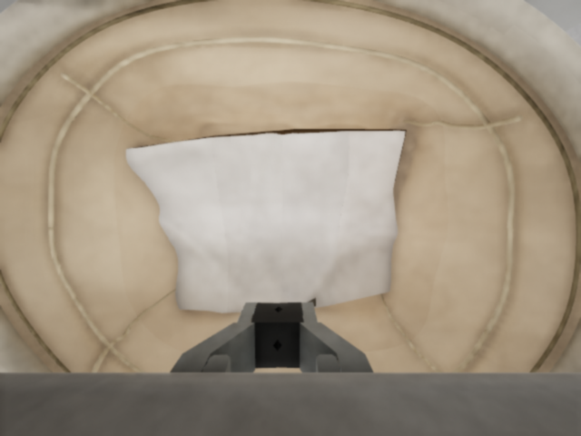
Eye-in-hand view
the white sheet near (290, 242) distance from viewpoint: 24.4 cm
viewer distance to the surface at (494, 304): 13.2 cm
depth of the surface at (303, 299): 24.3 cm
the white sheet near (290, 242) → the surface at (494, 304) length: 17.0 cm
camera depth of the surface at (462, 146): 14.4 cm
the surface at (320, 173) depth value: 20.7 cm
